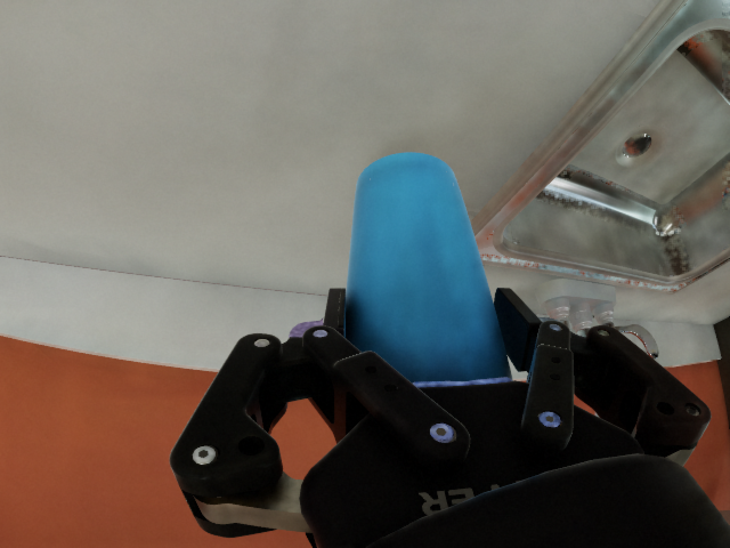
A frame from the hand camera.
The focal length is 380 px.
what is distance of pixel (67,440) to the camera 0.307 meters.
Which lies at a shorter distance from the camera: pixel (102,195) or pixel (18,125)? Pixel (18,125).
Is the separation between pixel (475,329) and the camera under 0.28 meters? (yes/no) Yes.
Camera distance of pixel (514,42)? 0.171 meters.
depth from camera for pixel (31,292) 0.345 meters.
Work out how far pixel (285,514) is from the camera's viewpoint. 0.066 meters.
